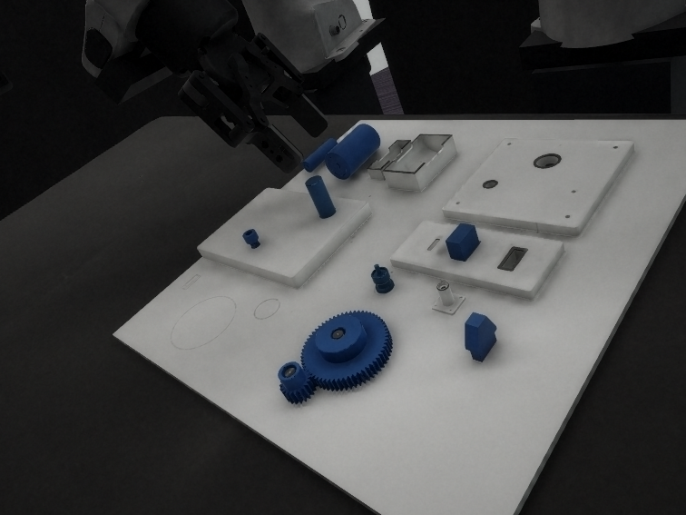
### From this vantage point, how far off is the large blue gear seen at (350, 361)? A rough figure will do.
The large blue gear seen at (350, 361) is at a depth of 34 cm.

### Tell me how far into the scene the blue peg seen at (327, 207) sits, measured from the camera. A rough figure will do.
Along the camera's viewing axis, the blue peg seen at (327, 207) is 48 cm out.

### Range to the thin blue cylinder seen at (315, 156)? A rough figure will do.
The range from the camera to the thin blue cylinder seen at (315, 156) is 60 cm.

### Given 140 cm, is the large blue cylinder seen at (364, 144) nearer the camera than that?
Yes.

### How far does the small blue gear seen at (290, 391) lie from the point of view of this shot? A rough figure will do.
The small blue gear seen at (290, 391) sits 34 cm from the camera.

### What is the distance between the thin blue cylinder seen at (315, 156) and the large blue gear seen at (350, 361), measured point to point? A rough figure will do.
distance from the thin blue cylinder seen at (315, 156) to the large blue gear seen at (350, 361) is roughly 32 cm

